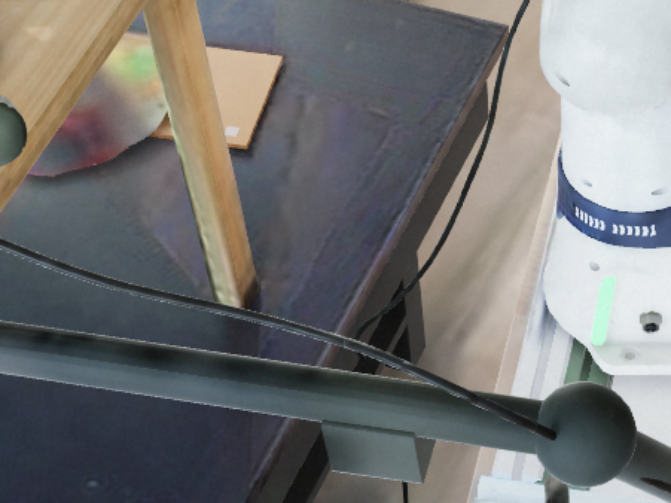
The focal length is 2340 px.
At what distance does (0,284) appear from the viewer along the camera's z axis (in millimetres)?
2336

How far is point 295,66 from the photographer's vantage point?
8.233 feet

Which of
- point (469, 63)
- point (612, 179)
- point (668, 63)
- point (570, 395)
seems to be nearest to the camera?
point (570, 395)

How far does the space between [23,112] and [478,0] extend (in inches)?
59.26

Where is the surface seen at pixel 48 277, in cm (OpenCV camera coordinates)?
(-28.6, 2.6, 233.7)

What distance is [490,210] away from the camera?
2.893 m

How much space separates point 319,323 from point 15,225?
1.138 ft

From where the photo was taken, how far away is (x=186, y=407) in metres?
2.212

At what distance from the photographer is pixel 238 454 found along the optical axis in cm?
217.0

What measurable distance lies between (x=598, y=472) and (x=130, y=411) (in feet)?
4.004

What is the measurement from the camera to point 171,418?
7.232 ft

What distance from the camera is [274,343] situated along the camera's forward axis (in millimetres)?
2255

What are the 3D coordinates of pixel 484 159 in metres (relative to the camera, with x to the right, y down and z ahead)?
(0.188, -0.116, 2.952)

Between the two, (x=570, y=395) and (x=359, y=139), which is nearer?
(x=570, y=395)

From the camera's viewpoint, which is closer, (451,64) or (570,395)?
(570,395)

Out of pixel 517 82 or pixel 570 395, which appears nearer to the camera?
pixel 570 395

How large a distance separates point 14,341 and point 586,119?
2.173ft

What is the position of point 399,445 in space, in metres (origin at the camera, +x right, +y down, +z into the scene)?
(0.029, 0.089, 1.071)

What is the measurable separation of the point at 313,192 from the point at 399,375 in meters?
0.414

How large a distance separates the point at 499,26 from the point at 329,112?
0.217 meters

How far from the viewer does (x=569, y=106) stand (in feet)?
5.510

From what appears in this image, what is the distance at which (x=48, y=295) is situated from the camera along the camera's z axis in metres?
2.321

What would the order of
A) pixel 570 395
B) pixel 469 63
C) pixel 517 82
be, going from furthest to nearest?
1. pixel 517 82
2. pixel 469 63
3. pixel 570 395
